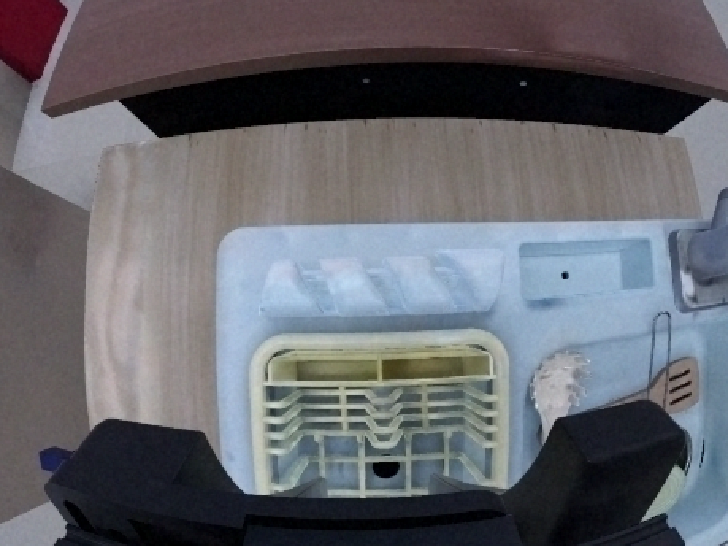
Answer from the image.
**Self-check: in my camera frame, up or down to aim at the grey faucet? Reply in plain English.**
Shift up.

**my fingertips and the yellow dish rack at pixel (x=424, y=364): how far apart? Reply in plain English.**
92 millimetres in a straight line.

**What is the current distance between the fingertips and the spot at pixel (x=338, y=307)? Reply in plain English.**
It measures 84 millimetres.

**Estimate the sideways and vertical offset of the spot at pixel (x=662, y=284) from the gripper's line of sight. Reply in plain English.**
I'd say 179 millimetres to the right and 56 millimetres up.

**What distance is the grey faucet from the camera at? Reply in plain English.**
157 millimetres.

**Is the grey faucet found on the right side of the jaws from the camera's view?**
yes

